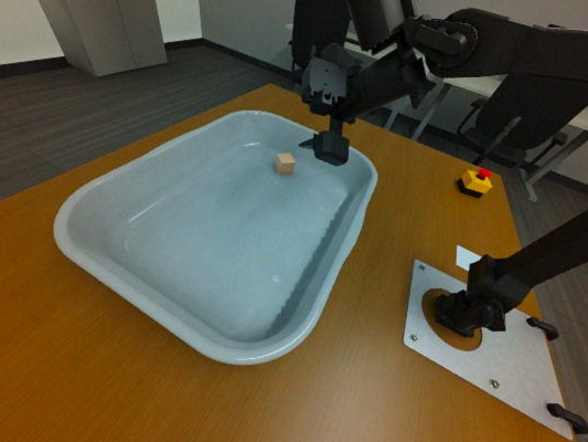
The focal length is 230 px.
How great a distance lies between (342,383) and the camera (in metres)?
0.37

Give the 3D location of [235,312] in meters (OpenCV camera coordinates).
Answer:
(-0.107, 0.164, 0.404)

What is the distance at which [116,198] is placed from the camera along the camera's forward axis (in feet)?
1.45

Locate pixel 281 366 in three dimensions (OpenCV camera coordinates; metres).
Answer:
(-0.021, 0.236, 0.367)

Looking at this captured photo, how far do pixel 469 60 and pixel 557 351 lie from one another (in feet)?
6.36

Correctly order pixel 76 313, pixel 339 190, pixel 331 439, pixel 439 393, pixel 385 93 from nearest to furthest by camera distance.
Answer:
pixel 385 93
pixel 331 439
pixel 76 313
pixel 439 393
pixel 339 190

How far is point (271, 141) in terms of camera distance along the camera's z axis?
2.456ft

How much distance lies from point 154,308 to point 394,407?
0.39 metres

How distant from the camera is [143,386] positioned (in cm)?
31.7

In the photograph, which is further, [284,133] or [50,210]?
[284,133]

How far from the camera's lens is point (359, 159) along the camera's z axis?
65.8cm

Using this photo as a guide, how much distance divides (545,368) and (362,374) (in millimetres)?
381

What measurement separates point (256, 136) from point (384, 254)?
53.4 cm

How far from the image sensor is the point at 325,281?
368mm

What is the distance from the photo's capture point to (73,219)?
1.184 ft

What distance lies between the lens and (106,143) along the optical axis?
5.642ft

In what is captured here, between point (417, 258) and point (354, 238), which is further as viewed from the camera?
point (417, 258)
